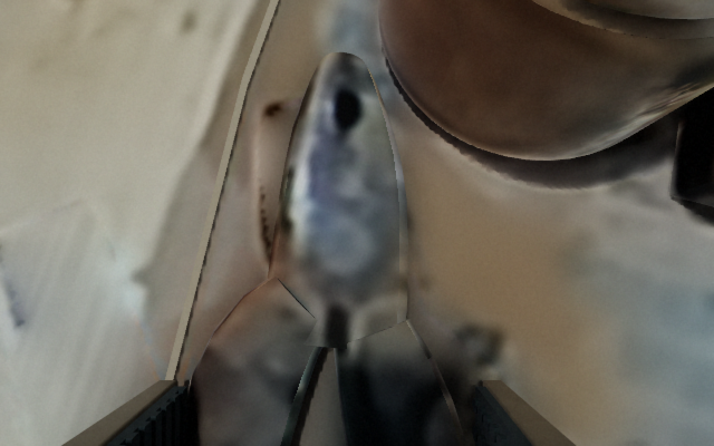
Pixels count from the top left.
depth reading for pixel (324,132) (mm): 104
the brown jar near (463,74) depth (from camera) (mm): 87
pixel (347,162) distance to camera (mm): 102
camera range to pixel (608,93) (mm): 75
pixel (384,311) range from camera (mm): 97
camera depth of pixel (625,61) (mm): 68
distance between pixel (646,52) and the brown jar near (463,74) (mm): 31
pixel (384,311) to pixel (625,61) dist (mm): 66
